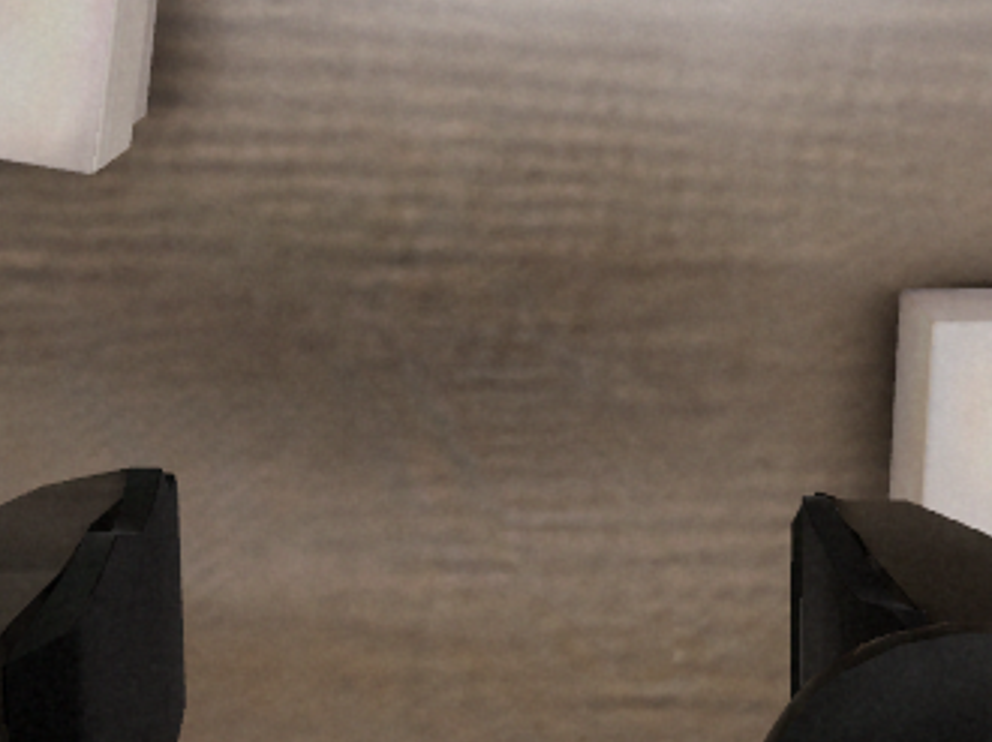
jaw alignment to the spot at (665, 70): 2.1 cm to the right / 4.7 cm up.
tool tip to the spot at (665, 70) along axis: 5.4 cm.
